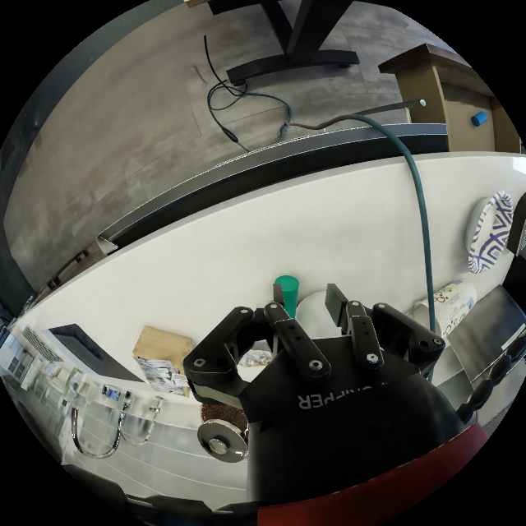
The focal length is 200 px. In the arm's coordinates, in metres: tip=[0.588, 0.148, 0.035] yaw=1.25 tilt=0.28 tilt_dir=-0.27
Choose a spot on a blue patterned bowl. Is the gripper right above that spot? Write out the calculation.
Blue patterned bowl: pixel (482, 250)
Going straight down, the gripper lands at: (294, 257)
Offset right in the image ~ 0.364 m
Offset up in the image ~ 0.023 m
Image right, in the arm's axes = (cos(yaw), sin(yaw)) = (cos(1.25), sin(1.25)) = (0.315, 0.949)
Image up, in the arm's axes = (-sin(yaw), cos(yaw)) = (-0.949, 0.315)
Move = offset right * image right + offset up * image up = 0.364 * (0.315, 0.949) + 0.023 * (-0.949, 0.315) = (0.093, 0.353) m
New position = tip + move = (0.588, 0.148) + (0.093, 0.353) = (0.681, 0.501) m
Distance to move = sqrt(0.093**2 + 0.353**2) = 0.365 m
Lined up (within 0.02 m)? 0.365 >= 0.02, so no
